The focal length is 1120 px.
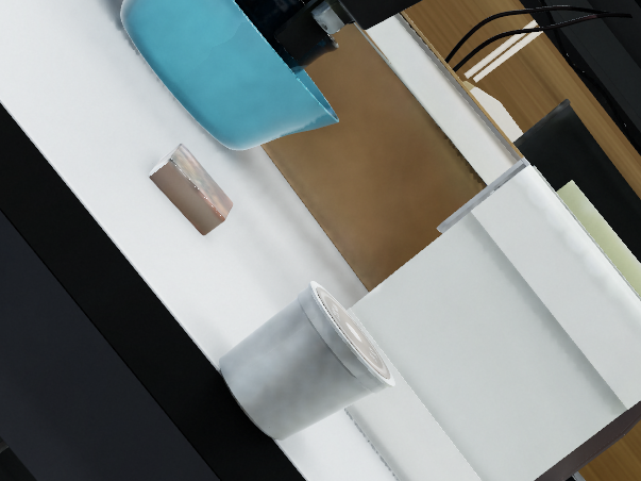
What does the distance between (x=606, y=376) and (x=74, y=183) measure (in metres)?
0.250

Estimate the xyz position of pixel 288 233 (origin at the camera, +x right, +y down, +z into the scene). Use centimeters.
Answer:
(-2.1, -0.4, 72.8)

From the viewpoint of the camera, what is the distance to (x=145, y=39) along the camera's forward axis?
2.294 feet

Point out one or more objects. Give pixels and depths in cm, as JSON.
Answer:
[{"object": "small white cup", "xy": [291, 386], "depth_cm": 38.3}, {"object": "small brown block", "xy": [212, 204], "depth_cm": 50.9}, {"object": "white plastic container", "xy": [525, 390], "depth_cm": 50.7}]

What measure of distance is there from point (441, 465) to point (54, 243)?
214mm

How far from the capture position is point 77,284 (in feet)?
1.311

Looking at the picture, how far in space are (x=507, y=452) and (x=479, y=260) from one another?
8.9cm

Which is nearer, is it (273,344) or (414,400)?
(273,344)

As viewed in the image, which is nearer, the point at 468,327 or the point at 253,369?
the point at 253,369

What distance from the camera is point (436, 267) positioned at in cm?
51.7

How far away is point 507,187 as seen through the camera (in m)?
0.510

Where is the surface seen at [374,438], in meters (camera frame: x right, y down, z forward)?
(0.025, 0.092, 0.518)

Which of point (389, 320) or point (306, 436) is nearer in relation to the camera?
point (306, 436)

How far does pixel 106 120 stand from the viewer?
20.03 inches

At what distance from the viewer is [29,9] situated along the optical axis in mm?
528

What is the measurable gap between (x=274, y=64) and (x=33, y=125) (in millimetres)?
290

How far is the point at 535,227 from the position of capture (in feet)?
1.663

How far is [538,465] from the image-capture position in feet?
1.657
